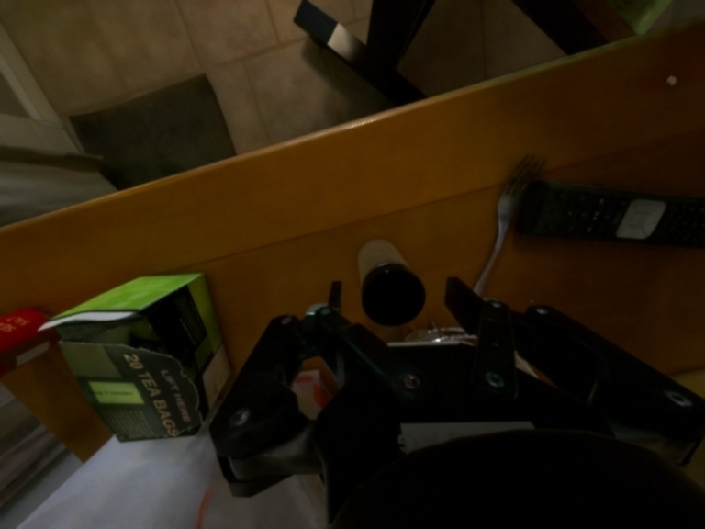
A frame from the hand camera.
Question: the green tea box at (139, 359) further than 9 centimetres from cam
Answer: Yep

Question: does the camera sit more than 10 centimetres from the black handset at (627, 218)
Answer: Yep

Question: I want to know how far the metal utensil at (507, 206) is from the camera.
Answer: 23.0 centimetres

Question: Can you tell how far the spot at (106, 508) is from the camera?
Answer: 19.0 centimetres

